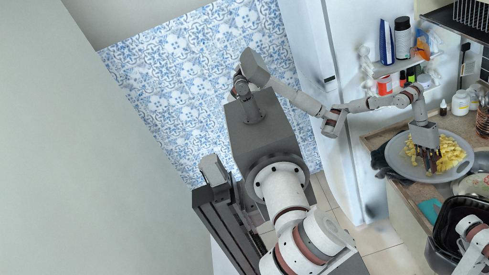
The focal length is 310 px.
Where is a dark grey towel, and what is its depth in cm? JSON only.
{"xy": [378, 161], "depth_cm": 135.6}
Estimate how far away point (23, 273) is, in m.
0.49
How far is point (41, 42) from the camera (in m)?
0.78
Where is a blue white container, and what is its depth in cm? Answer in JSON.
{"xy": [385, 55], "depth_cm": 129.9}
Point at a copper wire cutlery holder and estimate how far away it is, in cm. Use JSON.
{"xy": [485, 136], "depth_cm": 128.9}
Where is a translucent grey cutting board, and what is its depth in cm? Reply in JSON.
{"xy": [396, 160], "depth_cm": 134.7}
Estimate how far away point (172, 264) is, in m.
1.01
